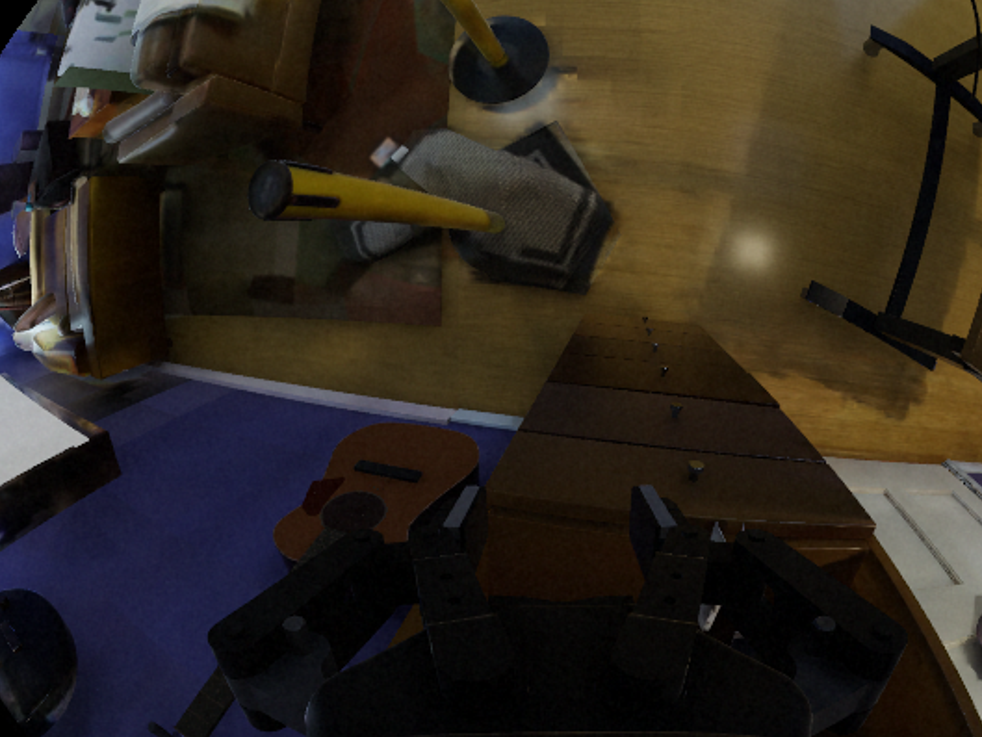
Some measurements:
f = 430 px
gripper lateral delta to the spot at (568, 587) - Right: 0.014 meters
Fingers up or down in cam image for the spot at (568, 587) - Down
lateral and vertical TCP move to the spot at (904, 589) - Right: 0.280 meters, down: 0.121 meters
finger-to-spot at (633, 440) gap - 0.305 meters
